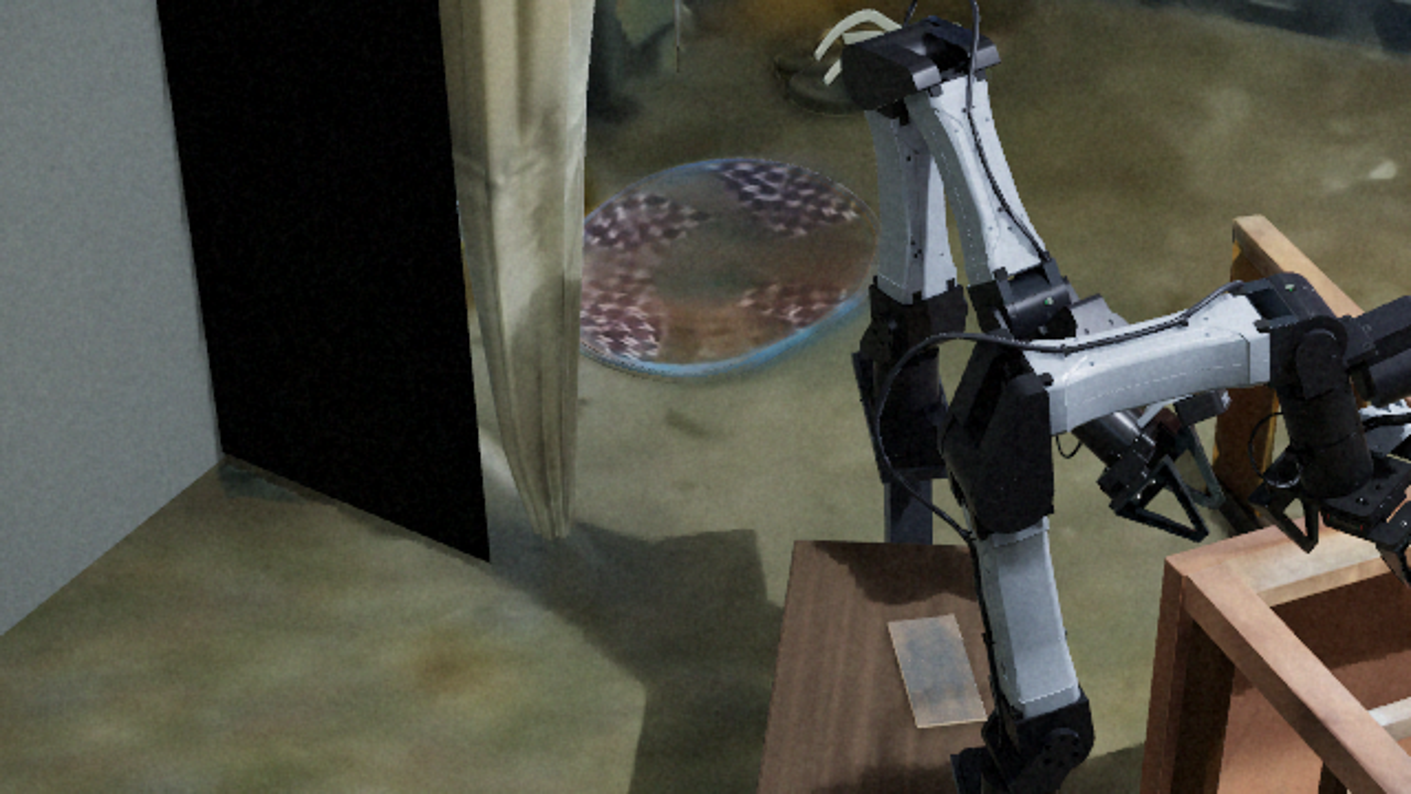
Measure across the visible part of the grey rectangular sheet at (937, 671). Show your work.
True span ≈ 6.5 cm
Edge pixels: (904, 681), (969, 662)
Apparent span = √((969 - 904)² + (681 - 662)²) = 68 px
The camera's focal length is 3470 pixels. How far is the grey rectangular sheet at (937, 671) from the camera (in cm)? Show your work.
Distance = focal length × true span / apparent span = 3470 × 6.5 / 68 = 331.7 cm
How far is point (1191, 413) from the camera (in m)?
3.030
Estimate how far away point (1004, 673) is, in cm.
273.0
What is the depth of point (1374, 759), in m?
2.881
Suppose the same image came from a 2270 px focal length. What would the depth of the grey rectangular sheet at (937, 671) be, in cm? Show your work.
Distance = focal length × true span / apparent span = 2270 × 6.5 / 68 = 217.0 cm
